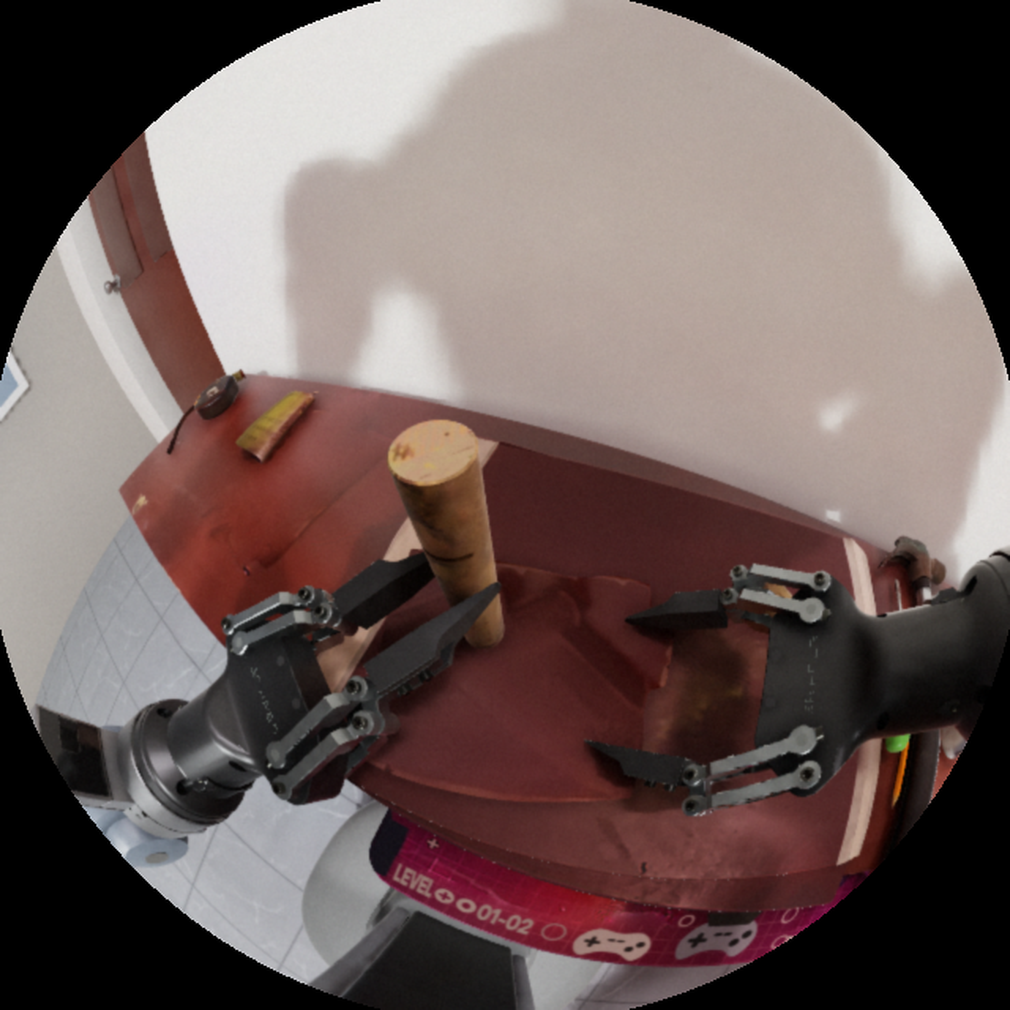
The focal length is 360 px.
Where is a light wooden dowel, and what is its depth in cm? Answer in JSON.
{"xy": [430, 493], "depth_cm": 8.2}
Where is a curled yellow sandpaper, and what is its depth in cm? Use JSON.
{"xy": [265, 442], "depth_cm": 30.7}
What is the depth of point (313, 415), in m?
0.352
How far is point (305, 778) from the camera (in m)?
0.087
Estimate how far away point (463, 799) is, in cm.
13.9
